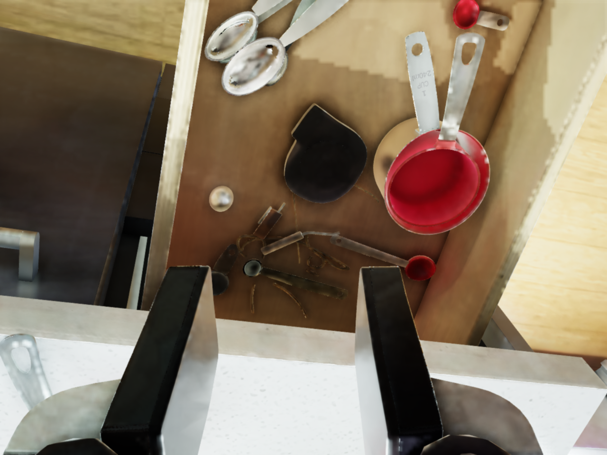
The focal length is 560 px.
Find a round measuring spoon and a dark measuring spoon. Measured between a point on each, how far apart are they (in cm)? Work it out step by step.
Round measuring spoon: pixel (253, 264), depth ≈ 49.2 cm
Dark measuring spoon: pixel (218, 275), depth ≈ 49.1 cm
Difference in the image plane ≈ 3.2 cm
Depth difference = 49.2 − 49.1 = 0.1 cm
Total distance = √(difference in the image plane² + depth difference²) = √(3.2² + 0.1²) = 3.2 cm
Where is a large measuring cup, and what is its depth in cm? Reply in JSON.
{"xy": [424, 71], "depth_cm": 39.3}
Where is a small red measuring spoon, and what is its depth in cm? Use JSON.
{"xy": [461, 18], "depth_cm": 41.8}
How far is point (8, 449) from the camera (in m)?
0.067
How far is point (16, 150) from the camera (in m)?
0.546
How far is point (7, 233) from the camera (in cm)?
35.9
